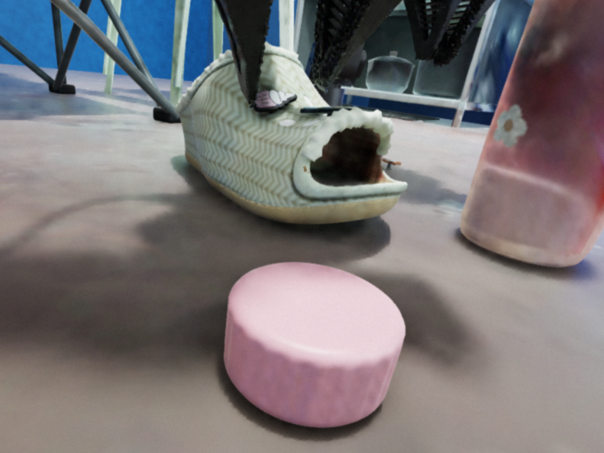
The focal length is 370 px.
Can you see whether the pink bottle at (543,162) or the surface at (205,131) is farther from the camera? The surface at (205,131)
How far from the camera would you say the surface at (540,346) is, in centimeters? 15.9 centimetres
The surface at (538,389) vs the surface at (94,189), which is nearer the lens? The surface at (538,389)
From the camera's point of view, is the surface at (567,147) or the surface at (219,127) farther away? The surface at (219,127)
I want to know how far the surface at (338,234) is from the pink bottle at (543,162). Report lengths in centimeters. 11.6 centimetres
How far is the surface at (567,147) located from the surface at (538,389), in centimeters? 14.0 centimetres
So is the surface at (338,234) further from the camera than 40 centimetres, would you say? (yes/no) No
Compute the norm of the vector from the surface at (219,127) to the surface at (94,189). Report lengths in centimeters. 9.9 centimetres
